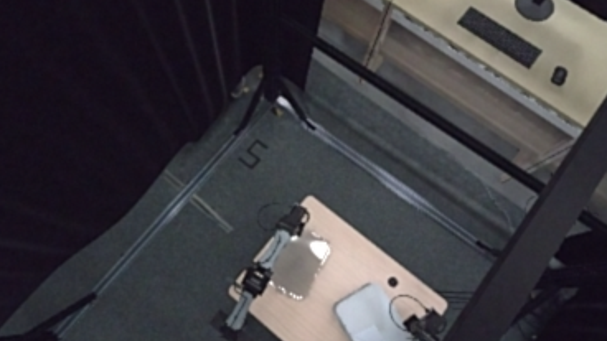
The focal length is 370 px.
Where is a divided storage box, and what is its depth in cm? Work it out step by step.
Pixel: (371, 300)
Edges: (348, 340), (395, 310)
Span in pixels = sqrt((395 - 348)^2 + (340 - 310)^2) = 56 px
Actual span ≈ 23.8 cm
Depth = focal length * actual span / span in pixels = 370 * 23.8 / 56 = 157.2 cm
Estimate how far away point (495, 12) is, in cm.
190.3
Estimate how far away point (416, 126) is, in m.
2.56
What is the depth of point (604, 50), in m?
1.85
